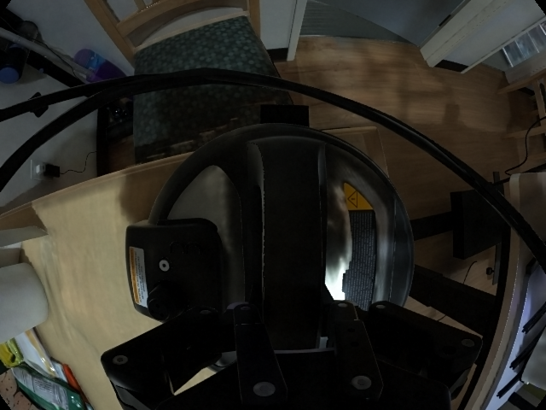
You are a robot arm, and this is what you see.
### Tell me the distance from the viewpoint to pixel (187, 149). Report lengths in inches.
20.3 in

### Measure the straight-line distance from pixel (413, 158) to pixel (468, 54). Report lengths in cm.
87.1 cm

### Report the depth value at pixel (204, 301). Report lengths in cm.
15.9 cm

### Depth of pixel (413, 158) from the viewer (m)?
1.027 m

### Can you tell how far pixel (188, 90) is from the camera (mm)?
506 mm

